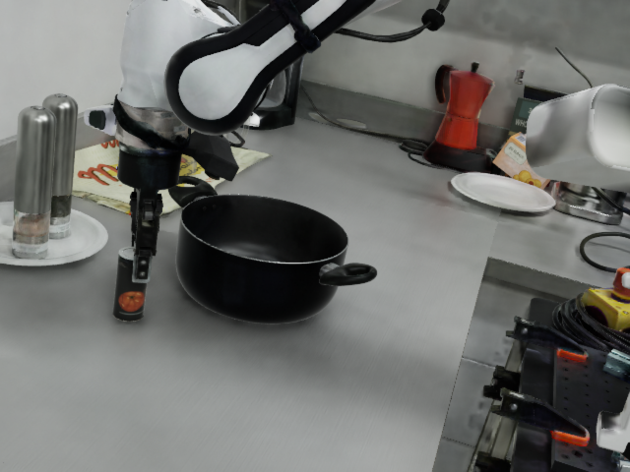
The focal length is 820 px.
**Tell me how far into the scene the empty white plate at (471,184) sits, measured from the camera.**
~190.8 centimeters.

**Tell me how far into the scene the black pot at (243,280) sits, measured from the camera.**
~107.5 centimeters.

**Tell me how far into the scene the spot at (158,236) sits, measured from the camera.**
~133.3 centimeters.

**Tell me how far into the scene the small spice jar at (123,302) sits, measured from the camera.**
~105.4 centimeters.

**Tell me how far into the scene the red moka pot at (455,136) sits, measured from the camera.**
~200.3 centimeters.

**Tell me how far into the scene the spot at (223,347) sits, measured from the camera.**
~105.3 centimeters.

**Is the spot at (154,244) or the grinder at (31,238) the nearer one?**
The spot at (154,244).

**Check if the spot at (369,269) is closer to camera than the spot at (414,211).**
Yes.

